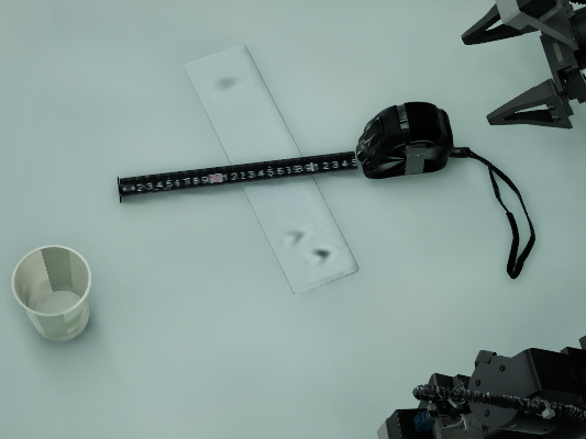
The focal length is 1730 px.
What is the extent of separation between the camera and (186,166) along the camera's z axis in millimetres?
1763

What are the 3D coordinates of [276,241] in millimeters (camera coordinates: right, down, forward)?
(-16, 22, 1719)

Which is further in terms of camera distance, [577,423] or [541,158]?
[541,158]

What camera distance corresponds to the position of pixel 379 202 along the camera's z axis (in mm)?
1743

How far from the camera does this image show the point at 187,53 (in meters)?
1.829

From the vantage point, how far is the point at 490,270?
5.598 feet

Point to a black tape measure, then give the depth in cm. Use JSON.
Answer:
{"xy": [396, 150], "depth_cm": 170.8}

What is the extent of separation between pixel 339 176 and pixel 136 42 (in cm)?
26.9

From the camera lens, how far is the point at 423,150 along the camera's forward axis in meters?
1.703

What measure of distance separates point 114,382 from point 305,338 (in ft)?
0.614

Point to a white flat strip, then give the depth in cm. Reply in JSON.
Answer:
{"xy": [290, 224], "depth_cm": 172.8}

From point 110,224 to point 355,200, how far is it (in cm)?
24.7

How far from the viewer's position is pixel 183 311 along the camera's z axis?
1.684 meters

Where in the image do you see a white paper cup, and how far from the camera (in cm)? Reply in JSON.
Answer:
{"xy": [59, 289], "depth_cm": 168.7}

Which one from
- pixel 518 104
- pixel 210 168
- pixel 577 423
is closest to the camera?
pixel 577 423

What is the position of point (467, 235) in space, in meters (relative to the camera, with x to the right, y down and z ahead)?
(0.175, 0.016, 1.725)

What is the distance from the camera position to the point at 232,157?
5.792ft

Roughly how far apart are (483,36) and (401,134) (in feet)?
0.434

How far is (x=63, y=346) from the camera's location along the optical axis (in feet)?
5.466

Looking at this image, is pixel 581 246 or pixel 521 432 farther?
pixel 581 246
